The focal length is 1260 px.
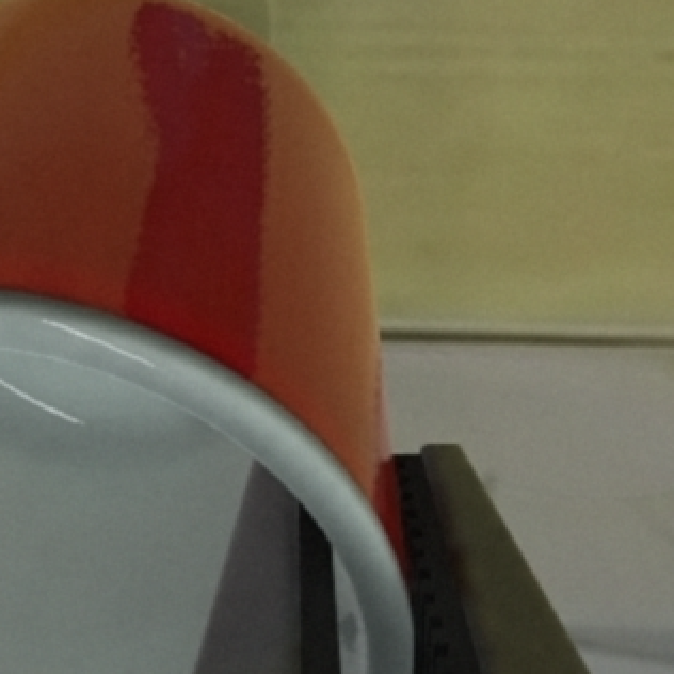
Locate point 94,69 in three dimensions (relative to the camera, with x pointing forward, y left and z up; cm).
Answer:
(14.4, 2.8, 3.1)

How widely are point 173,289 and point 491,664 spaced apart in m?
0.040

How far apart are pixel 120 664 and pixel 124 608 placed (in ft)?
0.035

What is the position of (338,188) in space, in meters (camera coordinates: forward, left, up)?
(0.163, 0.000, 0.019)

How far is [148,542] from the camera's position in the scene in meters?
0.186

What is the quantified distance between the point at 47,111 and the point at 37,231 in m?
0.028

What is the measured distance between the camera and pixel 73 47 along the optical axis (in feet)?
0.490

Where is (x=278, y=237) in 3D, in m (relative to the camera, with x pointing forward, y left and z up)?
(0.130, 0.006, 0.010)

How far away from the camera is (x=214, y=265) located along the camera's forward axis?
114mm

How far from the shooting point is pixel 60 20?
0.522 feet

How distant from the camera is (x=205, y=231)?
11.9 centimetres

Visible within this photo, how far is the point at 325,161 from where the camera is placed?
16.4cm

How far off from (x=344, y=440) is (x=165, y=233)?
0.081 ft

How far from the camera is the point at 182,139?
0.440 feet

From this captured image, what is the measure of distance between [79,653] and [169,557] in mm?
20

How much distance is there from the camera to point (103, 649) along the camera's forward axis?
0.553 feet

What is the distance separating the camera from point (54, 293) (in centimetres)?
9.9
